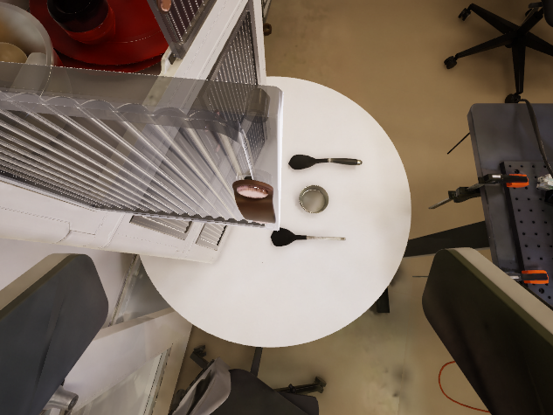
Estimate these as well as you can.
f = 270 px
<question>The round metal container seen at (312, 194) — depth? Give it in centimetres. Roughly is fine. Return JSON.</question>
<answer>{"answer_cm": 88}</answer>
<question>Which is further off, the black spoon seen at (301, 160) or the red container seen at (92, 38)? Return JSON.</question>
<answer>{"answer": "black spoon"}</answer>
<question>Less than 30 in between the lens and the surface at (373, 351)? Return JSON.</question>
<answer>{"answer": false}</answer>
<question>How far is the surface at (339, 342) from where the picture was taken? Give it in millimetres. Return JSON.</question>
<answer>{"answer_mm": 1434}</answer>
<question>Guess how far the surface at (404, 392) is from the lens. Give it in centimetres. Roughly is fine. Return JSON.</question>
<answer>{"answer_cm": 137}</answer>
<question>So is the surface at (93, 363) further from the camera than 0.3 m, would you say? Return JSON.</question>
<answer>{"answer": true}</answer>
